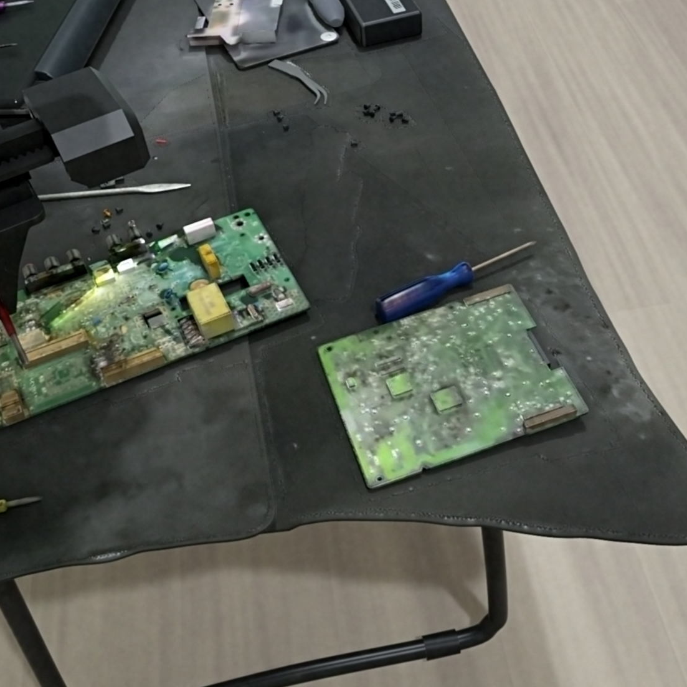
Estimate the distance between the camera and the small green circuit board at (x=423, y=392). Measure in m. The camera is 0.48 m from the small green circuit board at (x=423, y=392).
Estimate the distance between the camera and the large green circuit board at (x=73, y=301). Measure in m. The camera is 0.55 m from the large green circuit board at (x=73, y=301).
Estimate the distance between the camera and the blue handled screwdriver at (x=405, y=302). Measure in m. The camera is 0.51 m from the blue handled screwdriver at (x=405, y=302).
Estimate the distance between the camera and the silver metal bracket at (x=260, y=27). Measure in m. The camera is 0.73 m from the silver metal bracket at (x=260, y=27).
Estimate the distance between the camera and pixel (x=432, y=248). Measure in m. The camera is 0.56 m from pixel (x=432, y=248).
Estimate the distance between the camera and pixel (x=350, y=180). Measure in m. The camera is 0.61 m from pixel (x=350, y=180).
